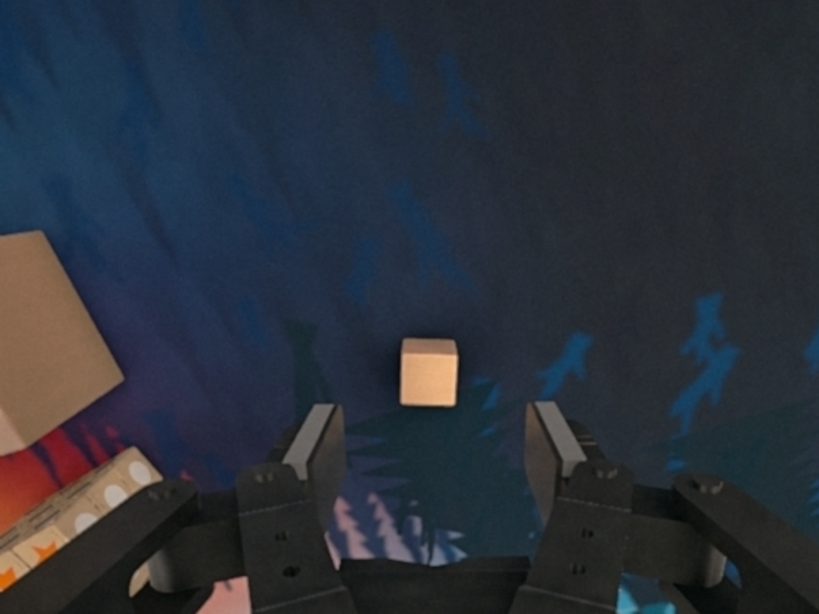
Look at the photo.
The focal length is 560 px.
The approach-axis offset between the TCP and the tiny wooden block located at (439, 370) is 2.0 inches.
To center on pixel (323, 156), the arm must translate left.
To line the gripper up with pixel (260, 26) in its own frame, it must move 4.5 inches up.
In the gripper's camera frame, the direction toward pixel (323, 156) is up.
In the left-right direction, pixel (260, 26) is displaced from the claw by 2.2 inches left.
